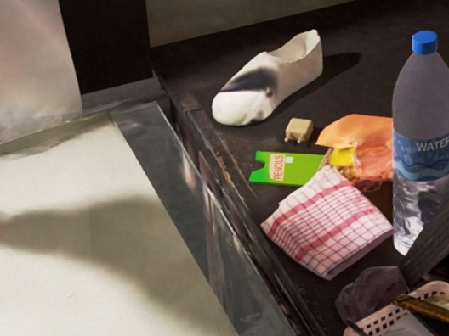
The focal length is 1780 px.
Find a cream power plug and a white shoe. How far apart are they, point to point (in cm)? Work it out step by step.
Cream power plug: at (303, 131), depth ≈ 251.6 cm
White shoe: at (258, 96), depth ≈ 256.2 cm
Gap across the image ≈ 8.4 cm
Depth gap = 256.2 - 251.6 = 4.6 cm
Total distance = sqrt(gap across the image^2 + depth gap^2) = sqrt(8.4^2 + 4.6^2) = 9.6 cm
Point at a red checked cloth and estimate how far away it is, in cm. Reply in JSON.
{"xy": [328, 204], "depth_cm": 234.1}
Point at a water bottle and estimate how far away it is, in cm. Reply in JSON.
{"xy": [433, 142], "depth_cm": 219.4}
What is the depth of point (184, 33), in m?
2.796
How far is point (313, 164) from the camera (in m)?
2.472
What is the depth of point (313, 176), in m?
2.393
